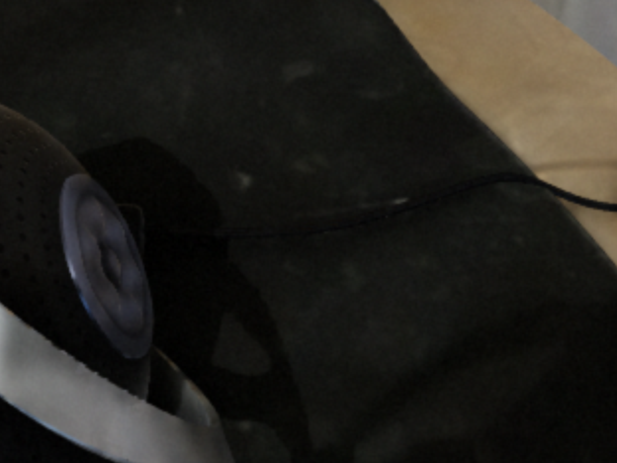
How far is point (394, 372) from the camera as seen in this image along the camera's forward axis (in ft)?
0.568

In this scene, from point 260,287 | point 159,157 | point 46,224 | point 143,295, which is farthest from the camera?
point 159,157

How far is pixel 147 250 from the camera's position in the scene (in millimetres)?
193

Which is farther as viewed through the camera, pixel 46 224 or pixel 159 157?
pixel 159 157

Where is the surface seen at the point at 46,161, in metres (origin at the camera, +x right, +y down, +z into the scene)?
(-0.054, -0.016, 0.112)

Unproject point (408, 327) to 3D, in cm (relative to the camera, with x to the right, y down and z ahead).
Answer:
(3.2, 3.0, 18.3)

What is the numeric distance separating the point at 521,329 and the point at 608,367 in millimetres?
35

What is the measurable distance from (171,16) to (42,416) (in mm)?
206

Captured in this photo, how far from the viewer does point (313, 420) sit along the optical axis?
0.162 meters

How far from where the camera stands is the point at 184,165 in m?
0.212

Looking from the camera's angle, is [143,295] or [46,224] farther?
[143,295]

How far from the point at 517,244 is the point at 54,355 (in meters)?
0.172

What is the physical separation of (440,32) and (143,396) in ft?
0.786

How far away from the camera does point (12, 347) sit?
0.076m

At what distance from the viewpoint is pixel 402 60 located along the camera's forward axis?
0.842 ft

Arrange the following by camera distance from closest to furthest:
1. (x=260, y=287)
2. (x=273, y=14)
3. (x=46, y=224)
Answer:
(x=46, y=224)
(x=260, y=287)
(x=273, y=14)

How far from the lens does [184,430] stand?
9.6 cm

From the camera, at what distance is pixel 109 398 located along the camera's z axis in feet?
0.273

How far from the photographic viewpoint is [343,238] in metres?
0.201

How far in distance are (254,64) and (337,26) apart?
4.6 centimetres

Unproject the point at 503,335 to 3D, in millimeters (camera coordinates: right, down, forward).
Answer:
(65, 33, 184)
